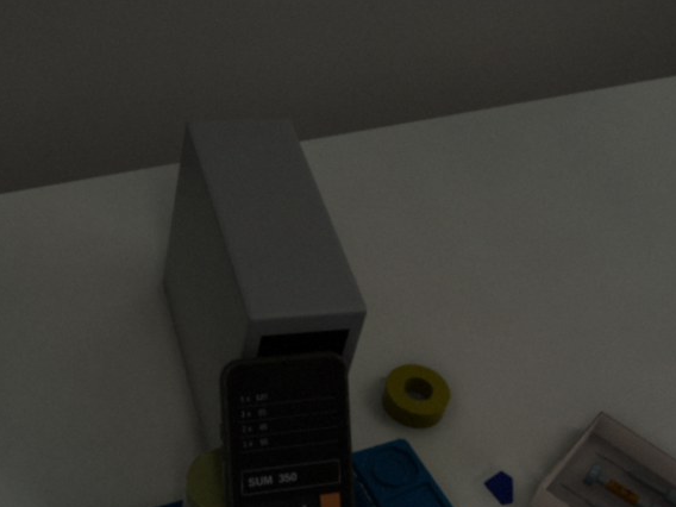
the black phone at [289, 407] z-depth:
78.3 centimetres.
dist the blue pick at [505, 496] to the bench power supply at [236, 269]:
26.3 centimetres.
camera-to-bench power supply at [236, 269] distance:
78.9 centimetres.
the blue pick at [505, 496] depth estimate:
89.9 centimetres.
front-most of point [506, 413], point [146, 148]:
Point [506, 413].
how much farther point [461, 166] is than point [101, 286]:
19.7 centimetres.
